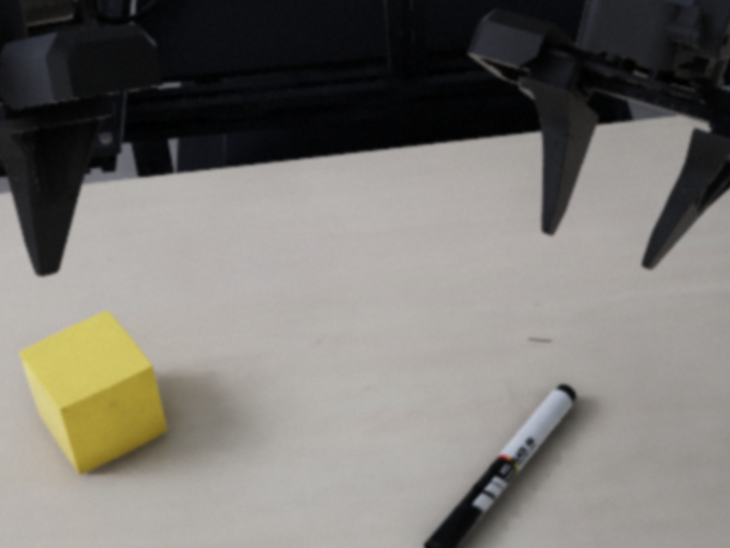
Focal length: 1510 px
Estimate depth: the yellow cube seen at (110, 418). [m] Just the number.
0.884
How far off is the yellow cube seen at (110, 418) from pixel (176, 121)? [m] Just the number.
0.387
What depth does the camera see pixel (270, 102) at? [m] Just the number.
1.197
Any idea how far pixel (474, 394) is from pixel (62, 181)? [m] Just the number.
0.354
